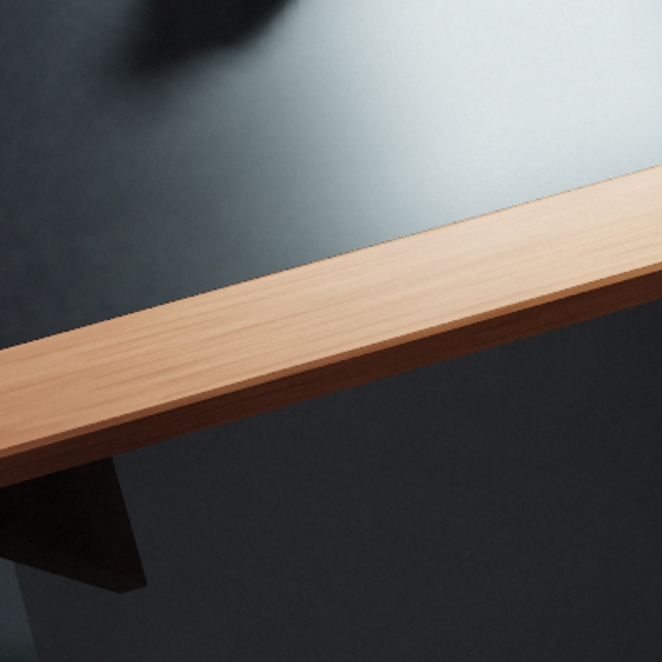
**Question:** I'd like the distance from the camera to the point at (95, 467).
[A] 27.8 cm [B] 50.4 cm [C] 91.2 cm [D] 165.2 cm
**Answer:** [C]

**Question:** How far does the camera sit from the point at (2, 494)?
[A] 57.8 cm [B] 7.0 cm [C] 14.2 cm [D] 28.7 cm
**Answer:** [A]

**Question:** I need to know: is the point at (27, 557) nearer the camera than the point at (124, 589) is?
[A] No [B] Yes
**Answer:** [B]

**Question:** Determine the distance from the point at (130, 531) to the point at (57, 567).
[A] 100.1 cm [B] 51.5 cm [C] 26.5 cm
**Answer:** [C]

